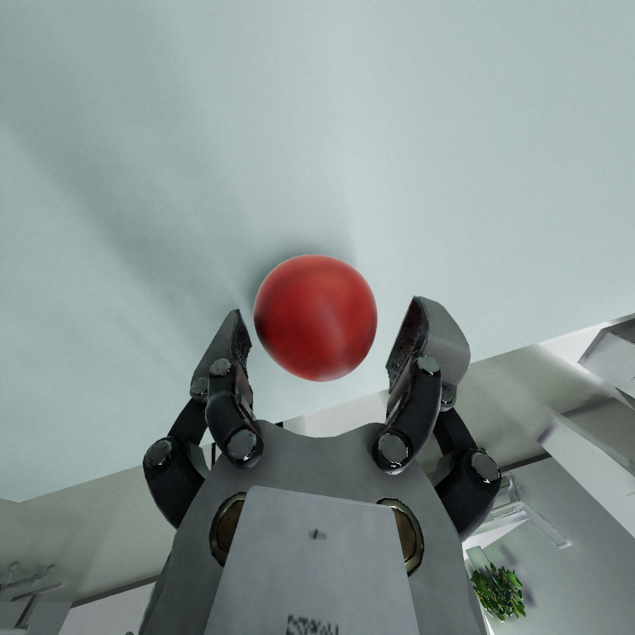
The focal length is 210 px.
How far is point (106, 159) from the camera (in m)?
0.098
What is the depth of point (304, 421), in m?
1.604
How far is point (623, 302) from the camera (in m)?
0.230
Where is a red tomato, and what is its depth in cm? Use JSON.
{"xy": [322, 333], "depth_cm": 9.5}
